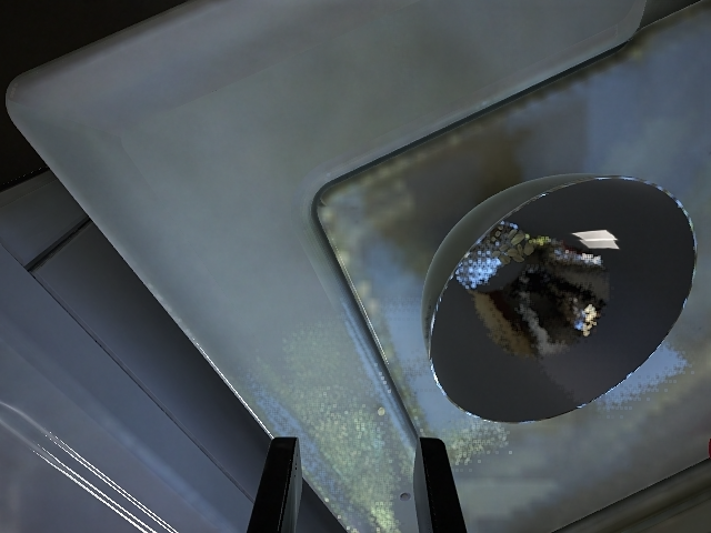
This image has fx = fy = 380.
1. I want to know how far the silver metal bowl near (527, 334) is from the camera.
21.7 centimetres
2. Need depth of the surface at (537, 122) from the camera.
18.6 centimetres
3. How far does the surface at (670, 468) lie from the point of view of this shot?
38.2 centimetres
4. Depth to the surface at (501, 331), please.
21.9 centimetres
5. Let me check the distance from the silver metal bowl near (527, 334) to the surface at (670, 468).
32.0 centimetres
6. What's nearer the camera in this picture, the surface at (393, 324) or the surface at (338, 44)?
the surface at (338, 44)
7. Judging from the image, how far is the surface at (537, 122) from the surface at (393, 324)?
13.0 centimetres
